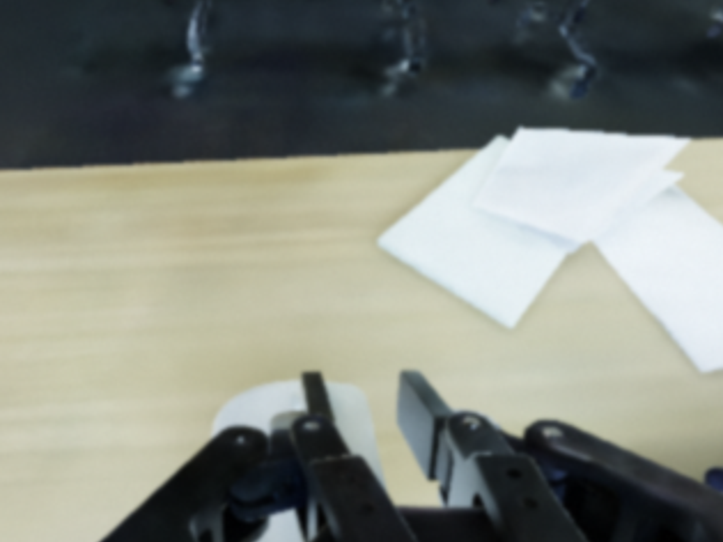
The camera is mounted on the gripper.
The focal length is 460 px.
From the viewpoint of this photo, the paper towel at (x=558, y=184) is 41.9cm away.
The spot at pixel (x=274, y=187) sits 40.9cm from the camera.
Depth-wise, the spot at pixel (x=467, y=279) exceeds the spot at pixel (x=196, y=345) by 7.5cm.
The real-world distance between the spot at pixel (x=196, y=345) and the paper towel at (x=558, y=184) is approximately 31.1cm.
The actual distance between the spot at pixel (x=320, y=122) and the spot at pixel (x=76, y=347) is close to 169.0cm.
